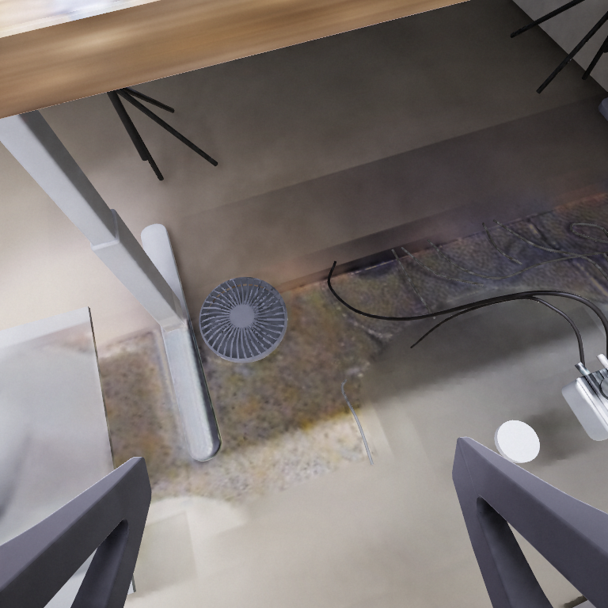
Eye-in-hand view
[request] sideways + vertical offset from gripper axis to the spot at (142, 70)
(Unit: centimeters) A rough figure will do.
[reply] 5 centimetres to the left, 10 centimetres up.
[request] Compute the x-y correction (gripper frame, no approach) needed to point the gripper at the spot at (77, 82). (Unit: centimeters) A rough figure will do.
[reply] 7 centimetres to the left, 10 centimetres up.
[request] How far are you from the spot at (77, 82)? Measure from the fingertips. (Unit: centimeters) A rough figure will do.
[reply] 14 centimetres.
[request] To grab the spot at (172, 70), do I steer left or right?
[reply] Left.
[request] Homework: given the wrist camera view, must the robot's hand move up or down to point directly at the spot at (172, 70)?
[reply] Up.
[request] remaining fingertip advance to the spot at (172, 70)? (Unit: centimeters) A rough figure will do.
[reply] 8 centimetres.
